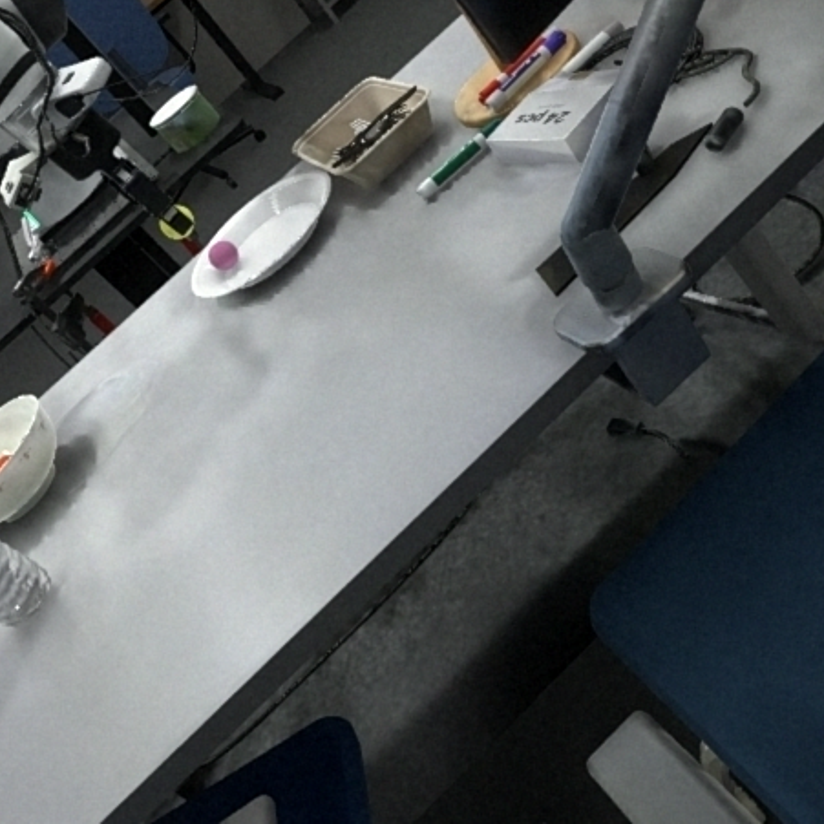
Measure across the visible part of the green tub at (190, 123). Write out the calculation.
True span: about 9.9 cm
Opposite edges: (168, 144), (211, 106)
Span in the image = sqrt((211 - 168)^2 + (144 - 106)^2) = 57 px
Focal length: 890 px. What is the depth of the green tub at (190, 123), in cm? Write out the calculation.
Distance from the camera = focal length * true span / span in the image = 890 * 9.9 / 57 = 154.6 cm
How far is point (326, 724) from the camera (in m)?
0.941
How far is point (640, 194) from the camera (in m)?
0.747
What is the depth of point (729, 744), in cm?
69.2
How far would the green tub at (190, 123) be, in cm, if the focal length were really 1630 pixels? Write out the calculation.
Distance from the camera = focal length * true span / span in the image = 1630 * 9.9 / 57 = 283.1 cm
